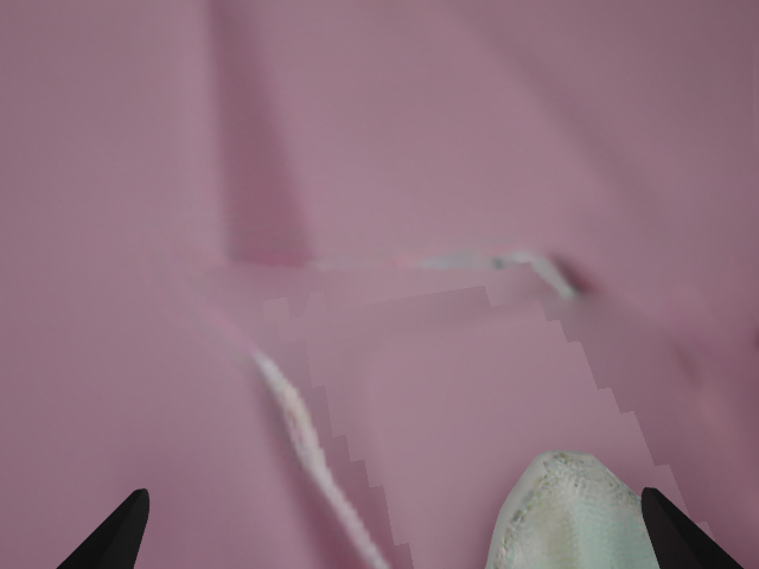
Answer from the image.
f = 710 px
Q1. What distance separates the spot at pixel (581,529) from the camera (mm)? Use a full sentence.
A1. In this image, the depth of the spot at pixel (581,529) is roughly 216 mm.

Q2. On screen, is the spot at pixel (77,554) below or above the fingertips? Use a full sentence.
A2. The spot at pixel (77,554) appears below the fingertips in the shot.

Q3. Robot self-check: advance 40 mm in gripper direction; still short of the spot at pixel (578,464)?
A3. Yes

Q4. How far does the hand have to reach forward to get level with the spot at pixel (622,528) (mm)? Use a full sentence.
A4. The along-axis distance from the fingertips to the spot at pixel (622,528) works out to 38 mm.

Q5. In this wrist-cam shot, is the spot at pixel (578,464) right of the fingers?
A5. Yes

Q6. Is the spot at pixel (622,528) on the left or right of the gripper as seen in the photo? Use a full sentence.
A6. Compared with the jaws, the spot at pixel (622,528) is off to the right.

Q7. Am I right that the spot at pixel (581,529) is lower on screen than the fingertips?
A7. Yes.

